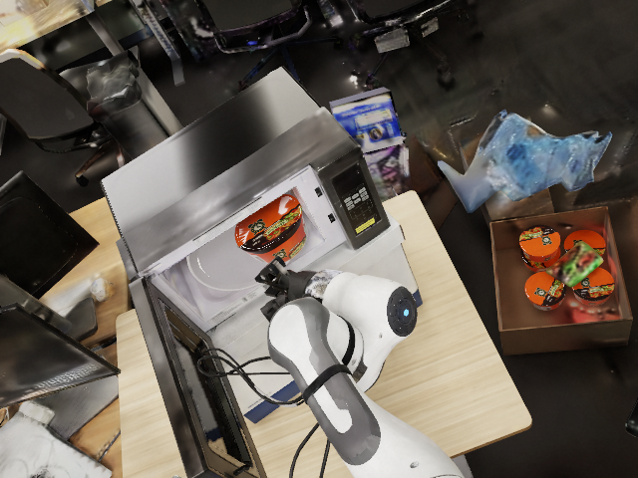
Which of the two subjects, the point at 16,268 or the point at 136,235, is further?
the point at 16,268

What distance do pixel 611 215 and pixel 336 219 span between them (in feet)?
5.196

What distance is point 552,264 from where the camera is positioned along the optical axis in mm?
2154

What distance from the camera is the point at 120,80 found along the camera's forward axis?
247.0cm

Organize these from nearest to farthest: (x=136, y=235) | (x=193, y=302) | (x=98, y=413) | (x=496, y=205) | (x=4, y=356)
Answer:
(x=136, y=235) < (x=193, y=302) < (x=4, y=356) < (x=98, y=413) < (x=496, y=205)

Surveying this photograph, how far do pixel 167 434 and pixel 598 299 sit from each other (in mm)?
1465

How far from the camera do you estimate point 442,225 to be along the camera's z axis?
251.2 cm

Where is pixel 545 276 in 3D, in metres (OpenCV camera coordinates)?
(0.815, 0.134, 2.136)

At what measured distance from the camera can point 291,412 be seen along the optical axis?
1.375 meters

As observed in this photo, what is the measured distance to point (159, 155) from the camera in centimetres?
113.4

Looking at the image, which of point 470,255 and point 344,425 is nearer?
point 344,425

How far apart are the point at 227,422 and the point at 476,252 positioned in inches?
63.88

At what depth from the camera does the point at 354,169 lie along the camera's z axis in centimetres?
102.2

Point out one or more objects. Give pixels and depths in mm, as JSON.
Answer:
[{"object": "noodle bowl", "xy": [590, 289], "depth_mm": 2056}, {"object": "black microwave", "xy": [310, 146], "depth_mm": 1020}, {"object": "green food packet", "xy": [572, 268], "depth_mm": 2096}]

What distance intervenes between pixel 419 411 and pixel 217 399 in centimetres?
48.2

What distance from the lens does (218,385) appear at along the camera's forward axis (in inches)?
40.88

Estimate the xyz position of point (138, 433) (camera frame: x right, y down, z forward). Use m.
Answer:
(-0.449, 0.484, 1.477)

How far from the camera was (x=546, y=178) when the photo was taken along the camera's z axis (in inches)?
87.00
